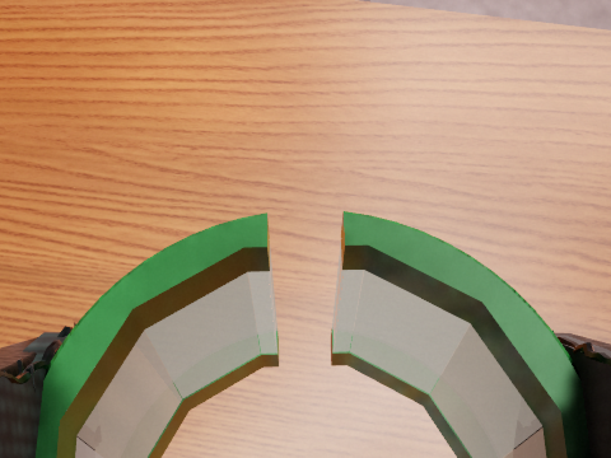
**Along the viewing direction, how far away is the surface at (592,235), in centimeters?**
The surface at (592,235) sits about 44 centimeters away.

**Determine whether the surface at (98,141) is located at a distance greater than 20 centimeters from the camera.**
yes

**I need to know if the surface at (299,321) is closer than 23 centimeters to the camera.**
no

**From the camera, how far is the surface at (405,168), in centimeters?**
That's 45 centimeters.

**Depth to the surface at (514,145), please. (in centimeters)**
Close to 45 centimeters.

